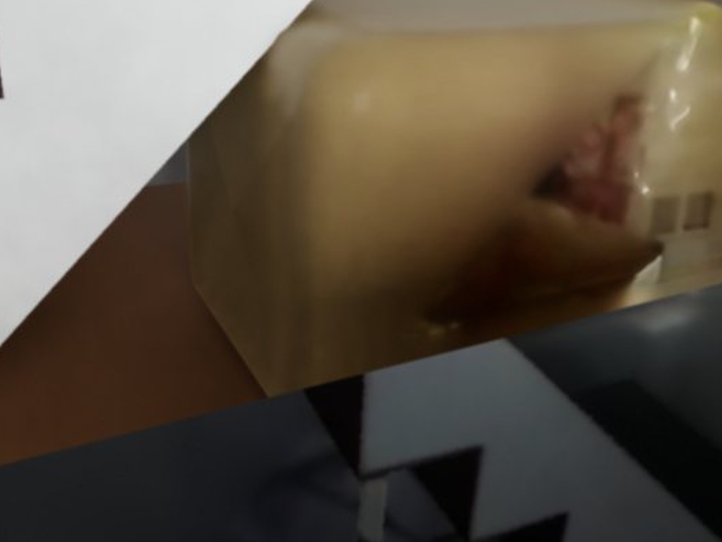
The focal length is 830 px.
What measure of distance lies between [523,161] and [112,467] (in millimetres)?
651

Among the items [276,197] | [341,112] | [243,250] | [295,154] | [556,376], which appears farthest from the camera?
[243,250]

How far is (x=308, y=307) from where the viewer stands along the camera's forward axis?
0.896 meters

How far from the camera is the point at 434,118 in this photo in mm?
816

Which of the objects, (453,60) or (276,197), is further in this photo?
(276,197)

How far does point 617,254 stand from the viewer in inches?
40.64

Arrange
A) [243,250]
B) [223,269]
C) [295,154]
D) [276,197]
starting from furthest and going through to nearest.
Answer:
1. [223,269]
2. [243,250]
3. [276,197]
4. [295,154]

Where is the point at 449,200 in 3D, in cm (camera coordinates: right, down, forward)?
(9.3, -7.4, 87.2)

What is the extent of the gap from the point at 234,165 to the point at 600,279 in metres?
0.475

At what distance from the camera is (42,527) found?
31.1 centimetres

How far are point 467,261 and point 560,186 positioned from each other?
0.138m

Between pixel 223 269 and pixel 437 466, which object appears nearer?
pixel 437 466

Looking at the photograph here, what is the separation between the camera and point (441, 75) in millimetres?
813

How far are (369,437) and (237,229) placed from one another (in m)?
0.714

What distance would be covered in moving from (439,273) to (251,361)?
1.019 feet

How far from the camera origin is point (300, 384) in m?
0.950

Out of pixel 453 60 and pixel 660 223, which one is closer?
pixel 453 60

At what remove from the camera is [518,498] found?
335mm

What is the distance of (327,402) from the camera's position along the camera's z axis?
387 mm

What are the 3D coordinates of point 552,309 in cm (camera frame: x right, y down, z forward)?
(23.5, 4.8, 102.1)

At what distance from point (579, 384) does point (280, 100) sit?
1.761ft

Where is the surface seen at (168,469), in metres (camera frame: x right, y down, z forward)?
(-0.078, 0.081, 0.342)

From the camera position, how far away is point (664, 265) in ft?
3.583
